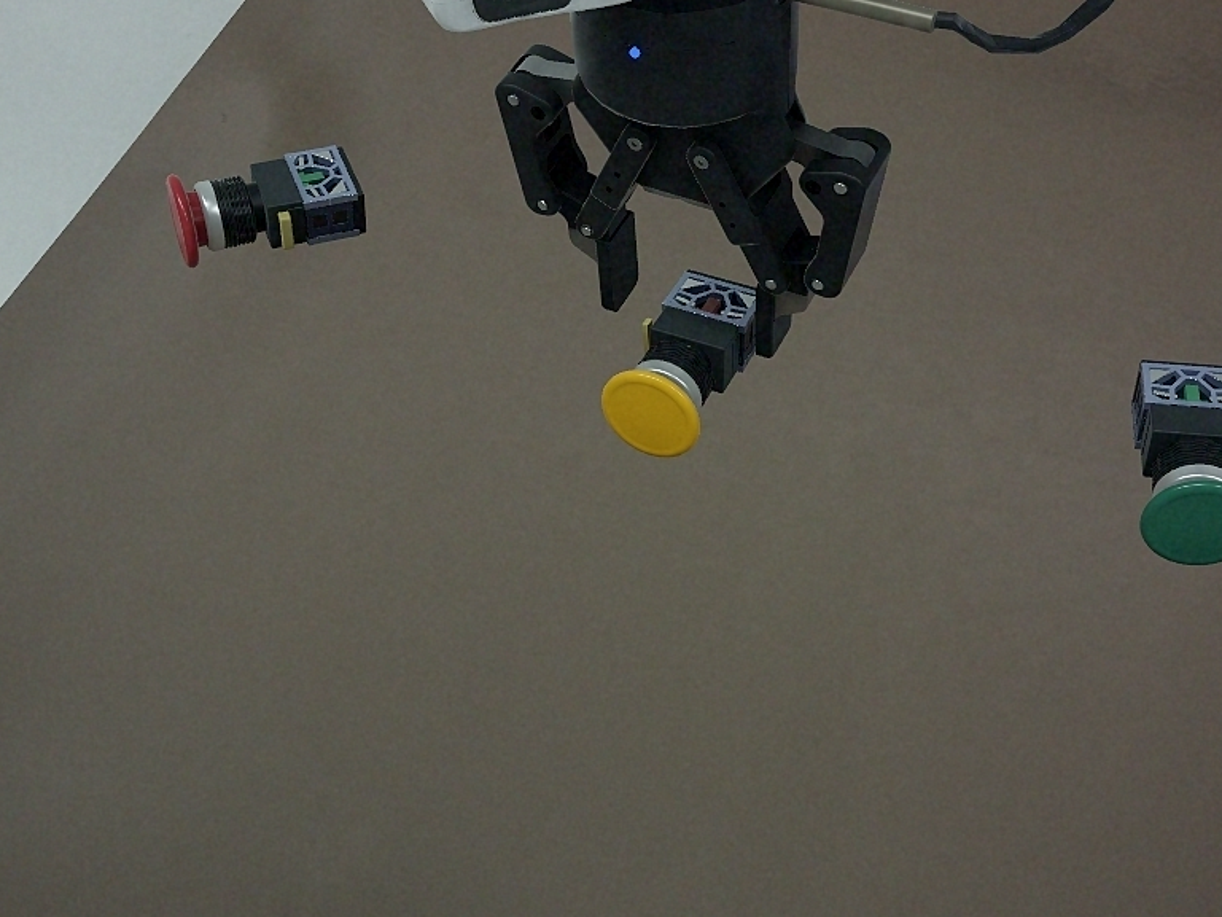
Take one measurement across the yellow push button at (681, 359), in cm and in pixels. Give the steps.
Real size ≈ 3.9 cm
Opposite edges: (642, 333), (725, 388)
Size in pixels = √((725 - 642)² + (388 - 333)²) = 100 px
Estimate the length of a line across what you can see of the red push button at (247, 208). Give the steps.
Real size ≈ 7.9 cm
Opposite edges: (173, 222), (361, 187)
Size in pixels = √((361 - 173)² + (222 - 187)²) = 191 px
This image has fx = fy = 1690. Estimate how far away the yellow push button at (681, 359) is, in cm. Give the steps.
Distance = focal length × real size / size in pixels = 1690 × 3.9 / 100 = 65.9 cm
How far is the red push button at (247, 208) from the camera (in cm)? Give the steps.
Distance = focal length × real size / size in pixels = 1690 × 7.9 / 191 = 69.9 cm
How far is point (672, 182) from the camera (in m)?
0.600
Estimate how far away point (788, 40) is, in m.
0.544
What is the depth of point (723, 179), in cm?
57.9
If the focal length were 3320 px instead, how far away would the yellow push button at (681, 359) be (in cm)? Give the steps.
Distance = focal length × real size / size in pixels = 3320 × 3.9 / 100 = 129.5 cm
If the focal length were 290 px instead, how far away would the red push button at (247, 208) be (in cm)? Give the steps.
Distance = focal length × real size / size in pixels = 290 × 7.9 / 191 = 12.0 cm
